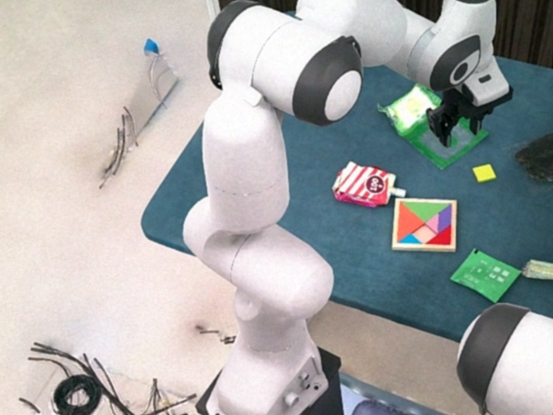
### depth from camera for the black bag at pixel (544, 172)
1.87 metres

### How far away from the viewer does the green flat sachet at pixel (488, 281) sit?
1.74 metres

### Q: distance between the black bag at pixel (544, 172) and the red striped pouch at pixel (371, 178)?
0.34 metres

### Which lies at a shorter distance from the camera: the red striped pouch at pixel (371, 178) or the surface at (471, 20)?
The surface at (471, 20)

